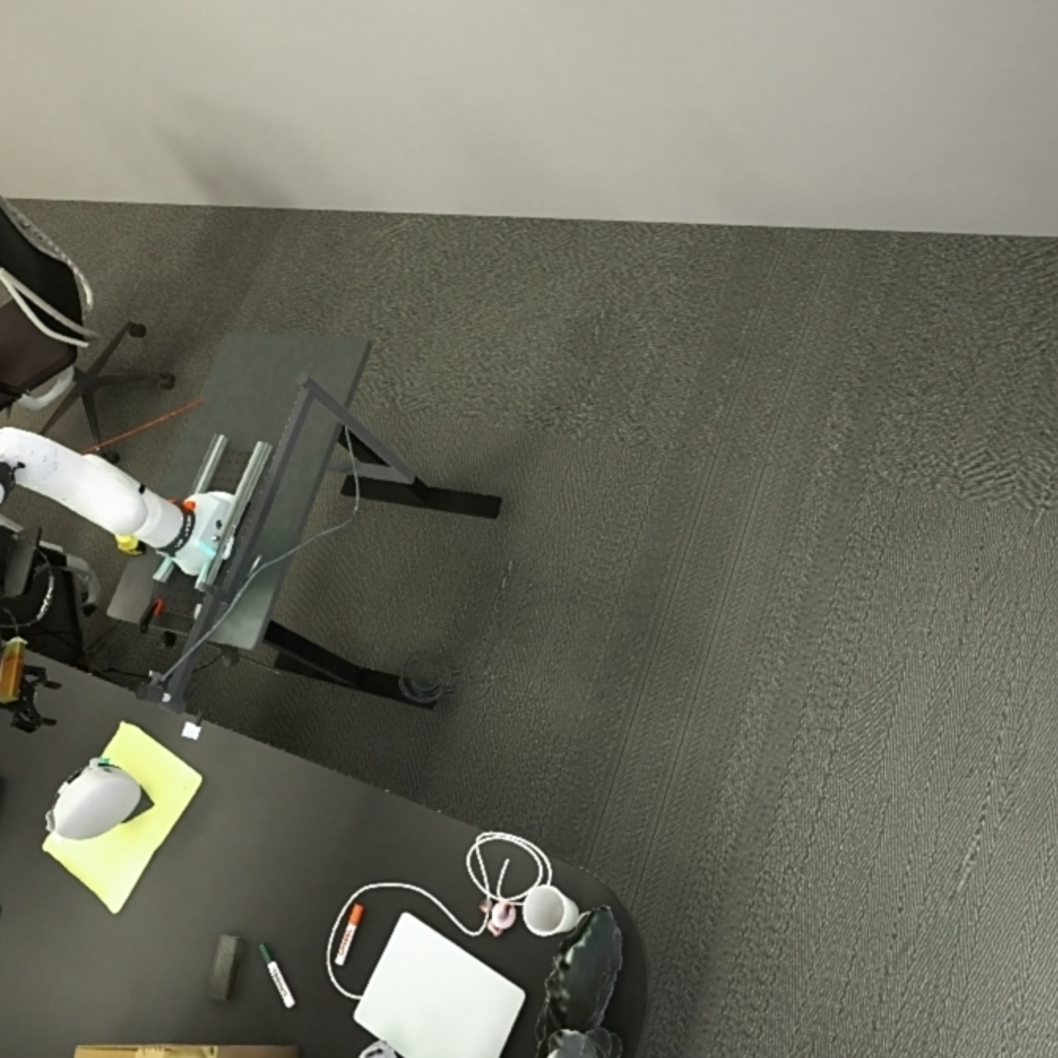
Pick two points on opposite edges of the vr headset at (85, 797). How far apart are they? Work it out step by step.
Real span: about 16.0 cm
Edges: (69, 777), (111, 829)
Apparent span = sqrt((111 - 69)^2 + (829 - 777)^2) = 67 px
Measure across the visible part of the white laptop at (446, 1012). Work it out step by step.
Real span: about 31.2 cm
Edges: (376, 966), (504, 1051)
Apparent span = sqrt((504 - 376)^2 + (1051 - 966)^2) = 154 px
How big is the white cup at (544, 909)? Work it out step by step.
Real span: about 10.9 cm
Edges: (523, 909), (578, 909)
Apparent span = 578 - 523 = 55 px
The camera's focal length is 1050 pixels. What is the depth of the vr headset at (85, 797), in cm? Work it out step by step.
Distance from the camera = focal length * real span / apparent span = 1050 * 16.0 / 67 = 250.7 cm
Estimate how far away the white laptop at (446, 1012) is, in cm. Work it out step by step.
Distance from the camera = focal length * real span / apparent span = 1050 * 31.2 / 154 = 212.7 cm
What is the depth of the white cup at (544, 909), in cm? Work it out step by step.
Distance from the camera = focal length * real span / apparent span = 1050 * 10.9 / 55 = 208.1 cm
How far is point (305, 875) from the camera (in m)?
2.286
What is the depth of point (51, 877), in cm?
256.6
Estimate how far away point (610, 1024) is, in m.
1.906
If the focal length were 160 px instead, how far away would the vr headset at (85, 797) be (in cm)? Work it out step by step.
Distance from the camera = focal length * real span / apparent span = 160 * 16.0 / 67 = 38.2 cm
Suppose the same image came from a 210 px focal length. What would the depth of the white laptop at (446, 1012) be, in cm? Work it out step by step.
Distance from the camera = focal length * real span / apparent span = 210 * 31.2 / 154 = 42.5 cm
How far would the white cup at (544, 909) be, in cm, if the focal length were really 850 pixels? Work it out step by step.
Distance from the camera = focal length * real span / apparent span = 850 * 10.9 / 55 = 168.5 cm
